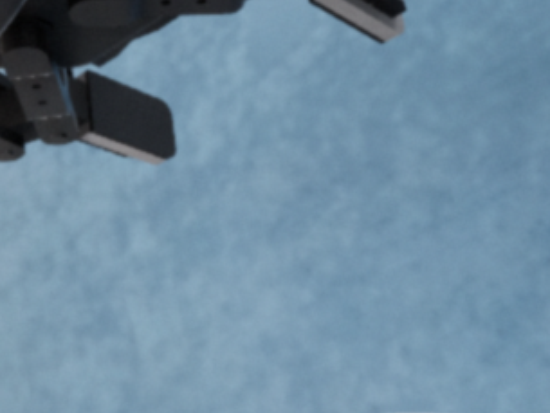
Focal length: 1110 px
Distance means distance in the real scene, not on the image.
direct distance point (91, 96)–point (431, 98):
35 cm
camera-to-point (267, 410) distance:
69 cm
point (529, 82) distance from viewpoint:
62 cm
point (347, 92) z-depth:
71 cm
closer to camera (point (31, 2) vs point (91, 96)):
point (31, 2)
depth at point (431, 98):
66 cm
